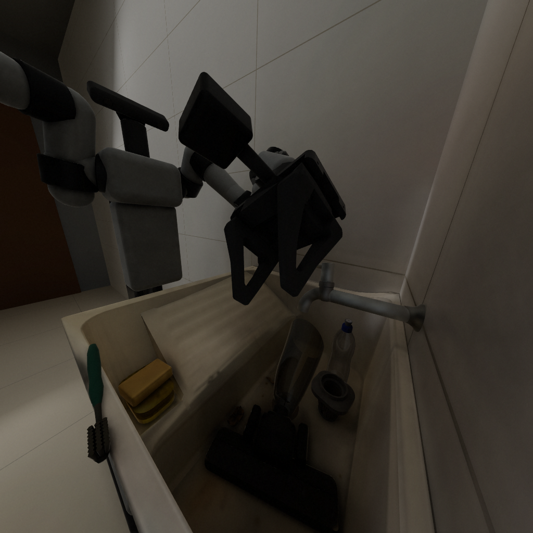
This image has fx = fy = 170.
The black vacuum floor nozzle at pixel (227,458) and the grey vacuum filter at pixel (323,385) are 244 mm apart.
The Euclidean distance from the smoky clear vacuum attachment at pixel (305,349) to the yellow scrubber at pixel (165,395) measures 353 mm.
The span of the grey vacuum filter from edge to edge is 84 mm.
The black vacuum floor nozzle appears at a camera distance of 316 mm.
Depth-wise, of the smoky clear vacuum attachment and the grey vacuum filter, the nearer is the grey vacuum filter.
Comparing the wall tap at pixel (408,315) with the clear bottle at pixel (344,344), the object at greater depth is the clear bottle.
